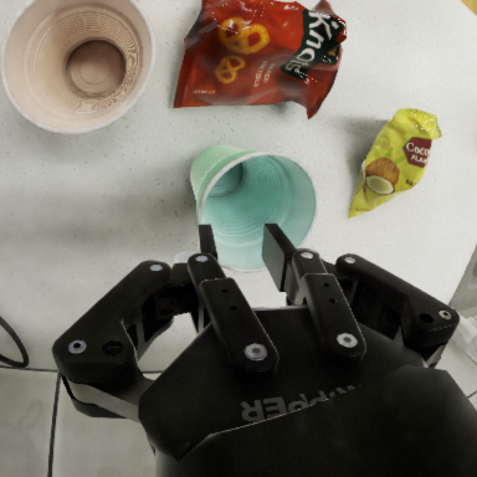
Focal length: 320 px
the orange plastic cup at (55,41) approach depth from the gripper tips = 0.09 metres
in-hand camera vertical offset from the gripper's centerline to the yellow snack bag at (390,149) = up 0.04 metres
the orange plastic cup at (55,41) side relative to gripper (left/right) = left
the yellow snack bag at (390,149) L-R distance from jaws = right 0.20 metres
the point at (203,102) depth value = 0.28 metres
delta to the red snack bag at (270,65) (gripper frame) = right 0.05 metres; up 0.11 metres; forward 0.11 metres
